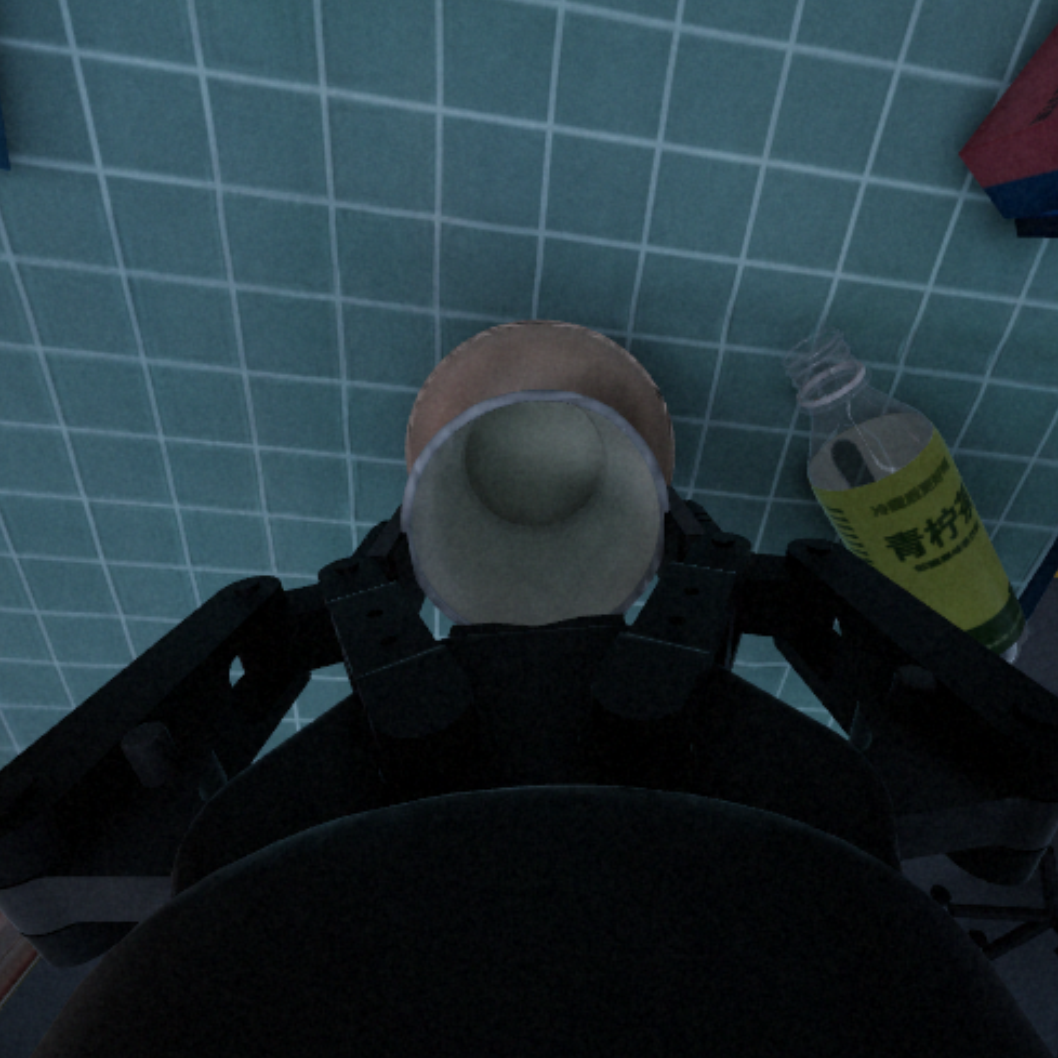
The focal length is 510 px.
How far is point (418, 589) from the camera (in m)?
0.135
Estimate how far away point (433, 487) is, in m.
0.149
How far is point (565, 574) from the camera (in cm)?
17.4
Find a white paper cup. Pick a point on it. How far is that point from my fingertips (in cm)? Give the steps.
Where the fingertips would meet: pixel (538, 524), depth ≈ 15.5 cm
White paper cup: pixel (507, 466), depth ≈ 20.3 cm
Forward = object depth − fingertip depth = 20.3 − 15.5 = 4.8 cm
Right of the fingertips ≈ -1.5 cm
Down from the fingertips ≈ -2.5 cm
Distance = √(forward² + right² + down²) = √(4.8² + (-1.5)² + (-2.5)²) = 5.6 cm
